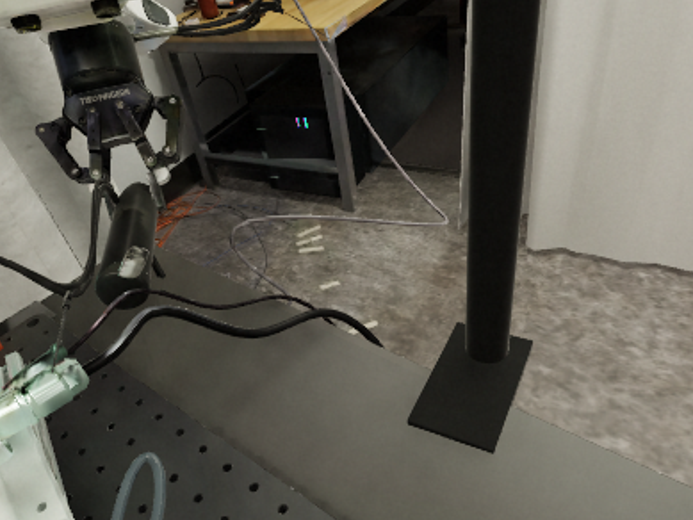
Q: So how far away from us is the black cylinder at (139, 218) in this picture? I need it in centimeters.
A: 46.6 cm
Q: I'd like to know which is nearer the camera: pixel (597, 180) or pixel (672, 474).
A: pixel (672, 474)
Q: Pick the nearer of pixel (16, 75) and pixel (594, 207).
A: pixel (16, 75)
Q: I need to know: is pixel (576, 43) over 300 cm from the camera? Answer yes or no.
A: no
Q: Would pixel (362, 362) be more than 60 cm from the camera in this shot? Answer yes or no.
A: no
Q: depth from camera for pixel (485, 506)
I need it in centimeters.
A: 31.7 cm
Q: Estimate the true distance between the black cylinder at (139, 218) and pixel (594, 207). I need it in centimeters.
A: 171.5 cm
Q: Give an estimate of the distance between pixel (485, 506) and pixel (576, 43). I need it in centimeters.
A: 157.5 cm
